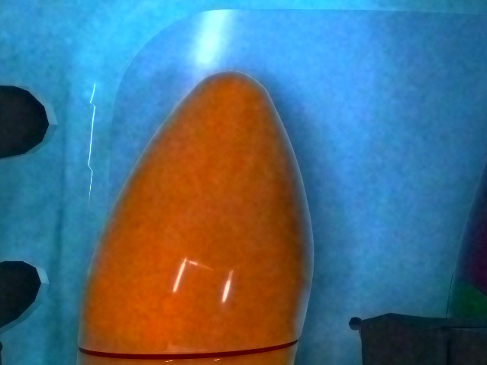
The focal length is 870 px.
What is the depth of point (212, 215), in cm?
12.8
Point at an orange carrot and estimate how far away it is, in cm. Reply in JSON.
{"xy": [225, 168], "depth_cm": 13.0}
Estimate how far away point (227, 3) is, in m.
0.157
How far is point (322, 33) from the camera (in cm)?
15.4
